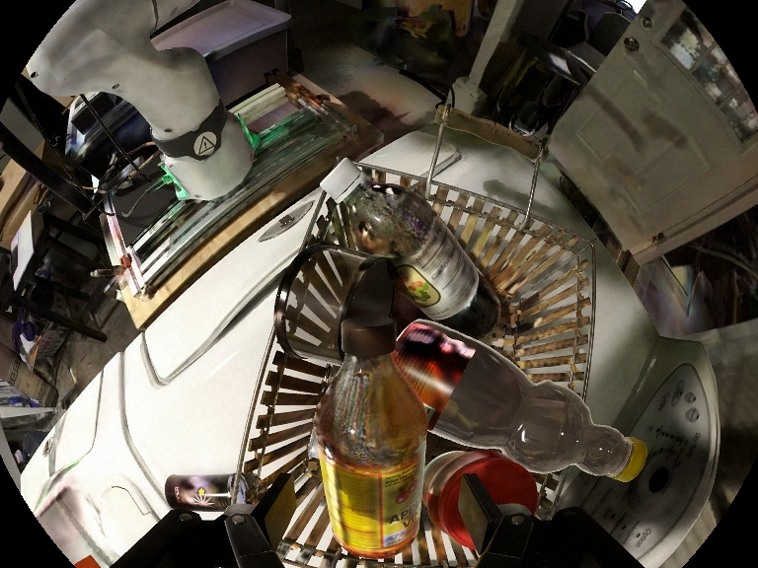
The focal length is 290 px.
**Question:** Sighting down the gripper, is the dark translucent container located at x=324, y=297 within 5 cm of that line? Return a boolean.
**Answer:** false

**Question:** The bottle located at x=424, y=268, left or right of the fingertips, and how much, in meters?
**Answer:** 0.033 right

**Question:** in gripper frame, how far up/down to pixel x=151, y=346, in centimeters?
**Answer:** 3.2 up

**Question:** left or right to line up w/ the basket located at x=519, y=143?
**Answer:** right

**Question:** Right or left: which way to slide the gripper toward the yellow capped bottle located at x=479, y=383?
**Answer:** right

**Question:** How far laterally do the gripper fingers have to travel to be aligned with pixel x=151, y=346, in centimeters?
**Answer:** 31.5 left

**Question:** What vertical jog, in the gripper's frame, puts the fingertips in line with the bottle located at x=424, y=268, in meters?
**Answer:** 0.118 up

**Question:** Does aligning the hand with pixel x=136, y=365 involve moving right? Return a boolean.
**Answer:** false

